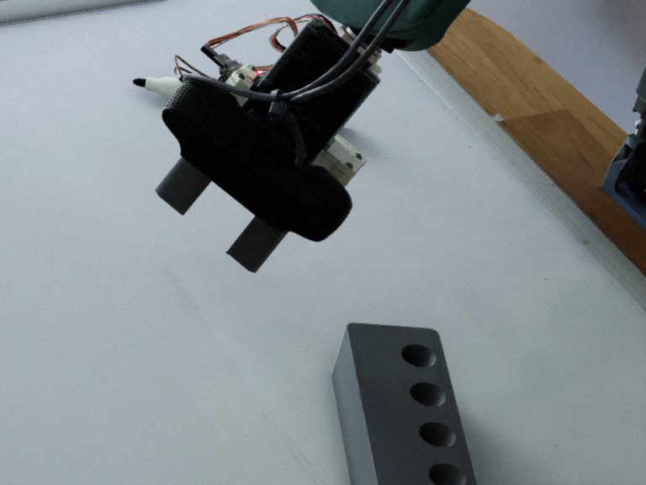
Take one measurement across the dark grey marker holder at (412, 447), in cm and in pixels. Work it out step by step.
True span ≈ 5.8 cm
Edge pixels: (339, 417), (455, 396)
Apparent span = √((455 - 339)² + (417 - 396)²) = 118 px
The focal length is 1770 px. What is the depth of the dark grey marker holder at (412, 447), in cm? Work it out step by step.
Depth = focal length × true span / apparent span = 1770 × 5.8 / 118 = 87.0 cm
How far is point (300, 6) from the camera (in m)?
1.15
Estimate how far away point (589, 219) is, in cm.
102.4
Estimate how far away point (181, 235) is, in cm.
95.6
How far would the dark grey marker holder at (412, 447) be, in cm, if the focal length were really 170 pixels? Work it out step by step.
Depth = focal length × true span / apparent span = 170 × 5.8 / 118 = 8.4 cm
